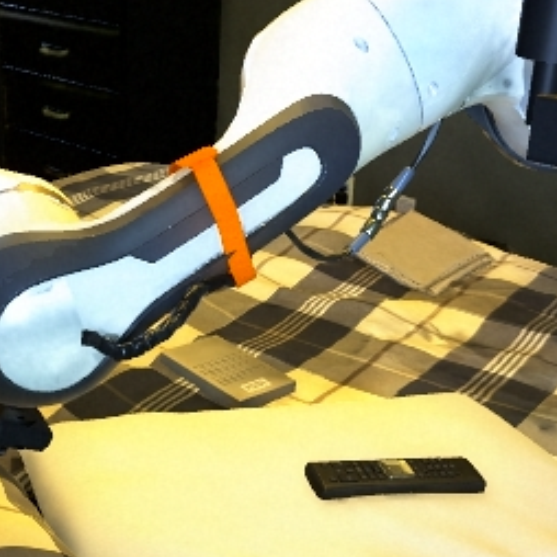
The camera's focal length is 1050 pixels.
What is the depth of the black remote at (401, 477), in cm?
117.8
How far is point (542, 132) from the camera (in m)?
0.375
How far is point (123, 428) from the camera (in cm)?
121.0
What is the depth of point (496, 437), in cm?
124.8
